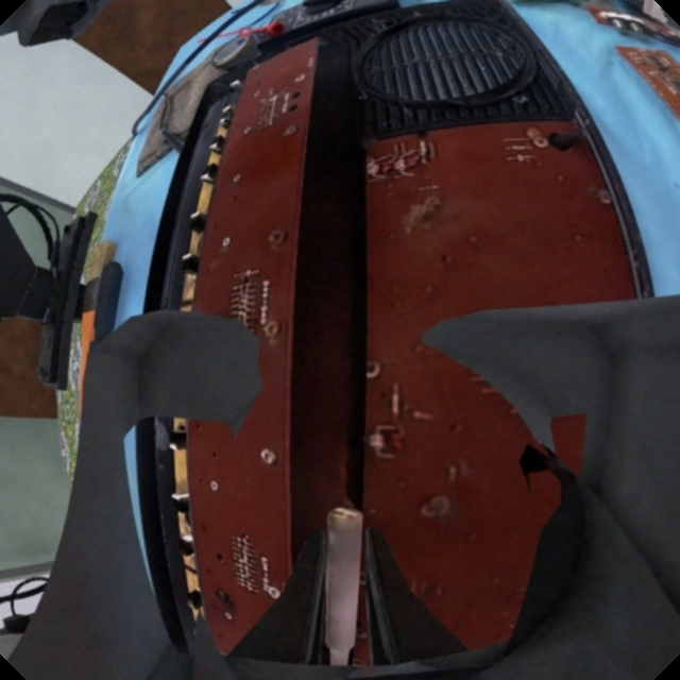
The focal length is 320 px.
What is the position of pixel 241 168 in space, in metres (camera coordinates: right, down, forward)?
(-0.047, -0.082, 0.132)

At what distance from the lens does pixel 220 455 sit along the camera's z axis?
4.41 inches

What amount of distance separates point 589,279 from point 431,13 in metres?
0.197

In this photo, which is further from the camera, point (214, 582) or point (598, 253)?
point (214, 582)

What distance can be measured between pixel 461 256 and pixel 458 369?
0.039 m

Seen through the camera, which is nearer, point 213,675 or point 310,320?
point 213,675

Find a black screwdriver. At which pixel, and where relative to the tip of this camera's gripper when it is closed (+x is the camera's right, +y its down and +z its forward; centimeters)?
(107,287), offset (-17.4, -11.0, 9.2)

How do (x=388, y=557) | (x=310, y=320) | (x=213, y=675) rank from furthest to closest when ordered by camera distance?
(x=310, y=320)
(x=388, y=557)
(x=213, y=675)

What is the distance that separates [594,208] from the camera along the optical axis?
0.277 ft

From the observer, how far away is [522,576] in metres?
0.077

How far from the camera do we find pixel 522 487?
0.085 meters

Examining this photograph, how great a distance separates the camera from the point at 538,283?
0.302 feet

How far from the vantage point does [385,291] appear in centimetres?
11.4

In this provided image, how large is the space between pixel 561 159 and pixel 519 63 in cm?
7.7

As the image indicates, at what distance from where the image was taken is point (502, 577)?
0.264 feet

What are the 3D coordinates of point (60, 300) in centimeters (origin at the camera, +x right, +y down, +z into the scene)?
(-30.8, -4.4, 25.4)

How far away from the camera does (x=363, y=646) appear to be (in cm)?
9.3

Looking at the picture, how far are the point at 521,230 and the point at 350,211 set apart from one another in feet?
0.233
